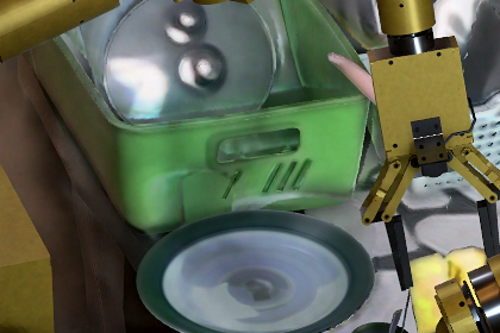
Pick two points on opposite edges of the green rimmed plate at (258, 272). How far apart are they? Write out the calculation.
True size ≈ 25.7 cm
Edges: (135, 278), (375, 278)
Size in pixels = 375 - 135 = 240 px
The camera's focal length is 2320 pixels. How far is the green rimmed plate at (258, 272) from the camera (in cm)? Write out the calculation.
Depth = focal length × true size / size in pixels = 2320 × 25.7 / 240 = 248.4 cm
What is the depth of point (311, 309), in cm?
248.8
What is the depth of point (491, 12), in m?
2.56
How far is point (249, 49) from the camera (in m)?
2.73
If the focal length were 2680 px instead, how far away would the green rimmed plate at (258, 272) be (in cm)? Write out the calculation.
Depth = focal length × true size / size in pixels = 2680 × 25.7 / 240 = 287.0 cm
